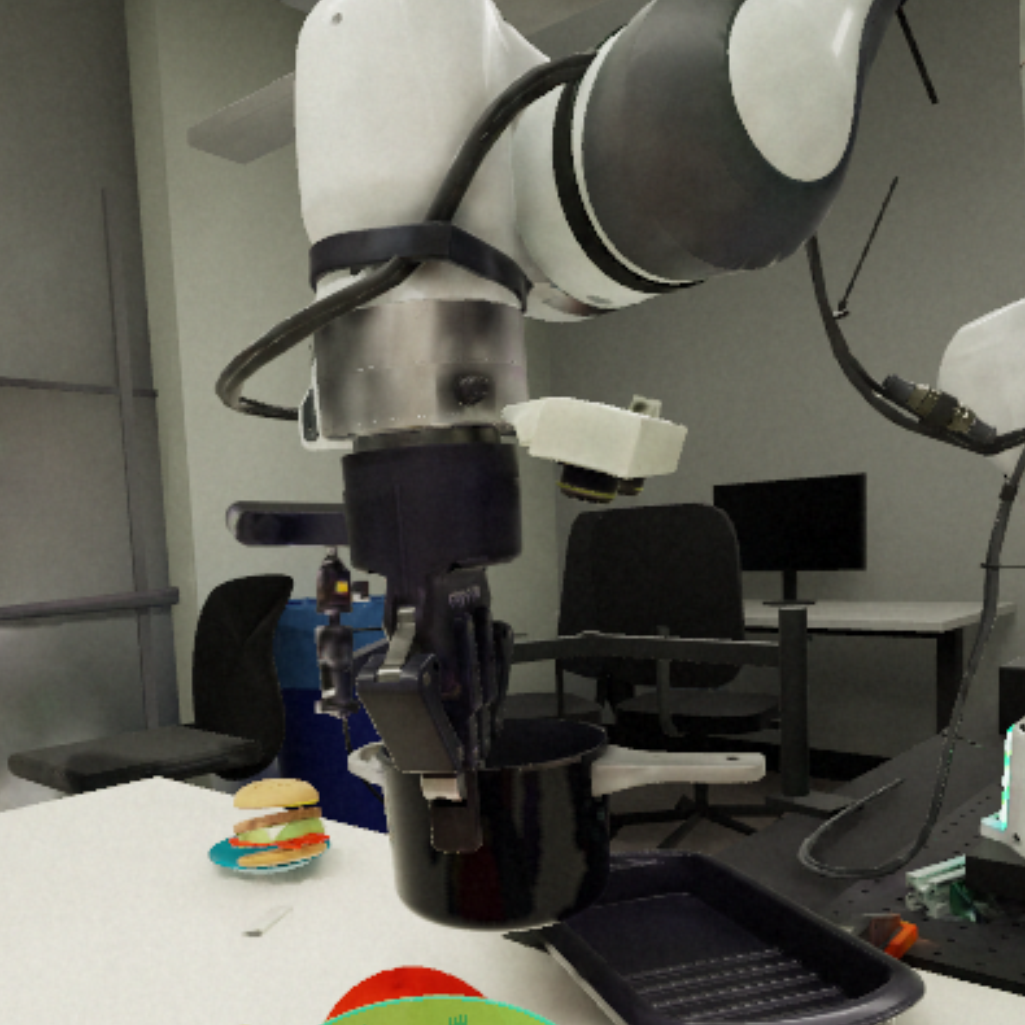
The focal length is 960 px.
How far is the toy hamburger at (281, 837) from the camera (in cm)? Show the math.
Actual size ≈ 6.8 cm
Endpoints: (239, 846), (326, 828)
Size in the image = √((326 - 239)² + (846 - 828)²) = 89 px
Depth = focal length · actual size / size in the image = 960 · 6.8 / 89 = 73.3 cm
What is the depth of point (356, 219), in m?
0.362
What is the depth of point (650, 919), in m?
0.616
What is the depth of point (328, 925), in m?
0.639
